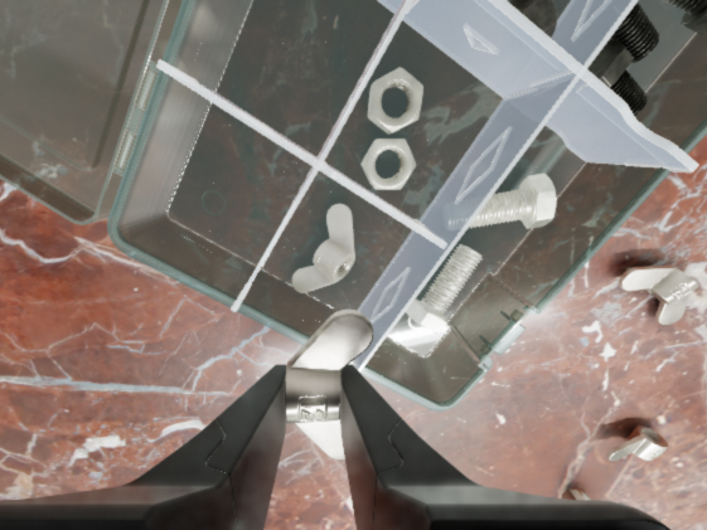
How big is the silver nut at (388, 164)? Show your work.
Actual size ~ 2.7 cm
Endpoints: (360, 164), (415, 164)
Apparent size = 415 - 360 = 55 px
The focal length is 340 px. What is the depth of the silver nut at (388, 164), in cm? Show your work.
Distance from the camera = focal length * actual size / apparent size = 340 * 2.7 / 55 = 16.7 cm
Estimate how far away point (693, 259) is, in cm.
20.4
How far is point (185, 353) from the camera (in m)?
0.230
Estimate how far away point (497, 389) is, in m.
0.241
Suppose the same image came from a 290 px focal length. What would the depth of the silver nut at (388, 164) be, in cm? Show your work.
Distance from the camera = focal length * actual size / apparent size = 290 * 2.7 / 55 = 14.2 cm
